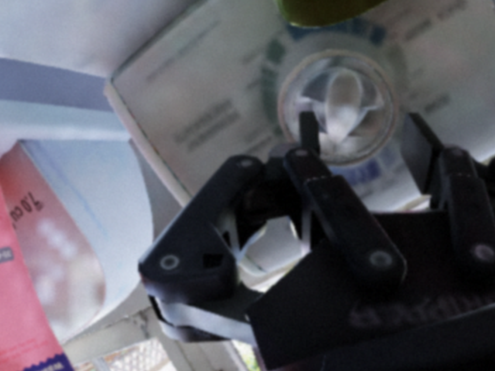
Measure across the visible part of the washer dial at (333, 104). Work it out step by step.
Real size ≈ 6.0 cm
Opposite edges: (294, 79), (383, 137)
Size in the image = √((383 - 294)² + (137 - 79)²) = 106 px
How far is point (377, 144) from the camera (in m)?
0.217
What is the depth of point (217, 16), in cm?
19.9
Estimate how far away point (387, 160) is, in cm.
22.4
